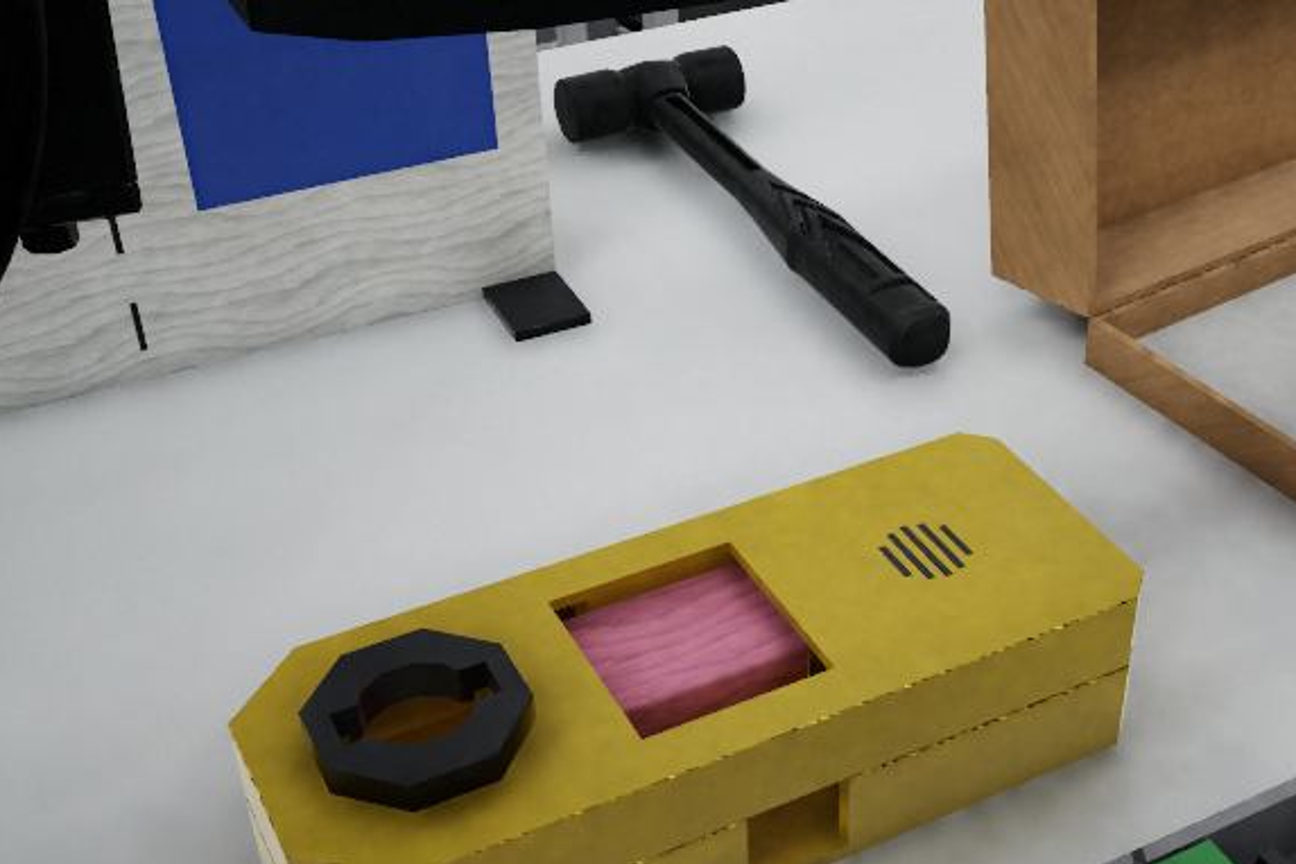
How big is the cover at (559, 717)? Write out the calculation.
Actual size: about 19.0 cm
Endpoints: (263, 836), (1076, 511)
Apparent size = sqrt((1076 - 263)^2 + (836 - 511)^2) = 876 px
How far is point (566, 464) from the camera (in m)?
0.511
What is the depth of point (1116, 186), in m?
0.592
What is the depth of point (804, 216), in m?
0.587
